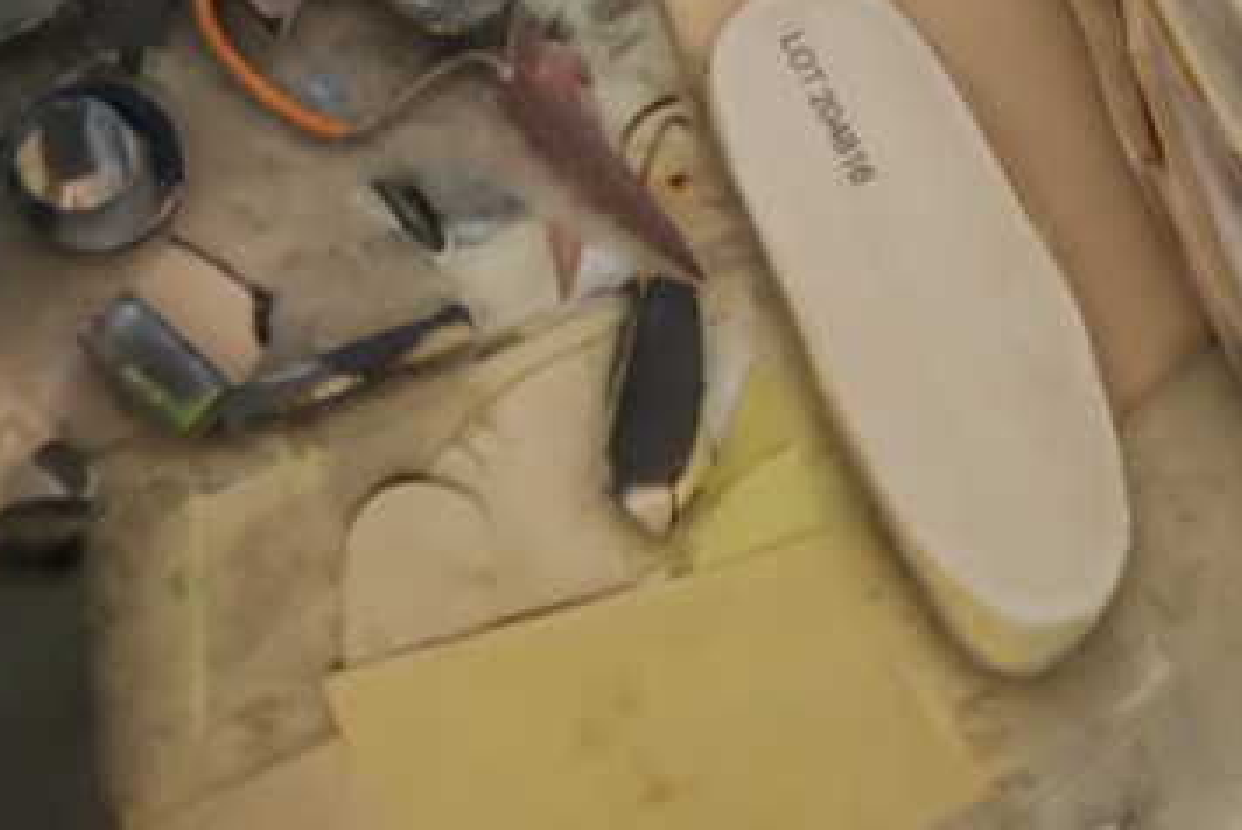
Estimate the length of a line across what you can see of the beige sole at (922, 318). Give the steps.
True size: about 9.2 cm
Opposite edges: (811, 364), (1059, 262)
Size in the image = sqrt((1059 - 811)^2 + (364 - 262)^2) = 268 px
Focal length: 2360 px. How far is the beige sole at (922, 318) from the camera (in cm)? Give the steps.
Distance from the camera = focal length * true size / size in the image = 2360 * 9.2 / 268 = 81.0 cm
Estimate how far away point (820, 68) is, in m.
0.818
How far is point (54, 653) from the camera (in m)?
0.807
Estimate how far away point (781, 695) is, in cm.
81.9
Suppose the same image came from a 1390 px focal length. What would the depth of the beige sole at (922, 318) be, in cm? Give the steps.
Distance from the camera = focal length * true size / size in the image = 1390 * 9.2 / 268 = 47.7 cm
